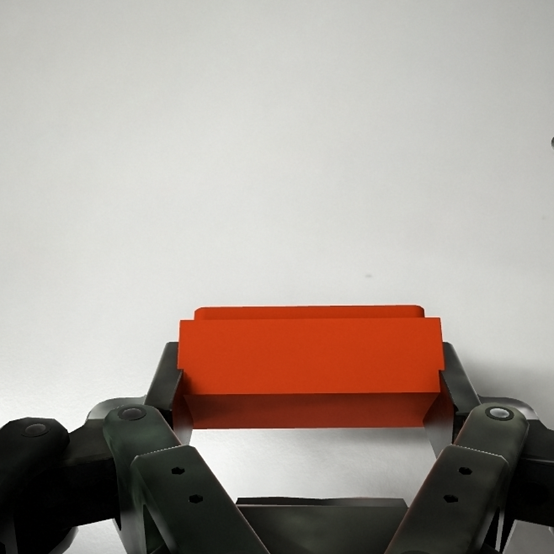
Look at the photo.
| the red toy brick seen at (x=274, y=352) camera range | 18.5 centimetres |
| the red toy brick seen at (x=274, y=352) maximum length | 6.4 centimetres |
